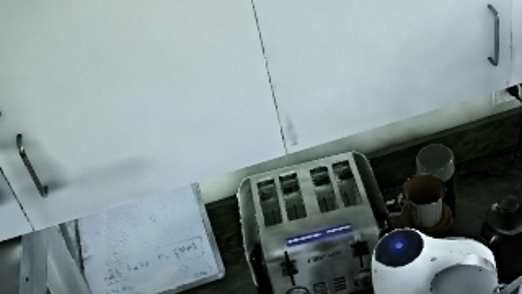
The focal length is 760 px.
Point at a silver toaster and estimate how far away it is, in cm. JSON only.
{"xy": [296, 252], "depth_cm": 145.0}
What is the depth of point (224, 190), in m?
1.669
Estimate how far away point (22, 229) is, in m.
1.153
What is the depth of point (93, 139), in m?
1.104
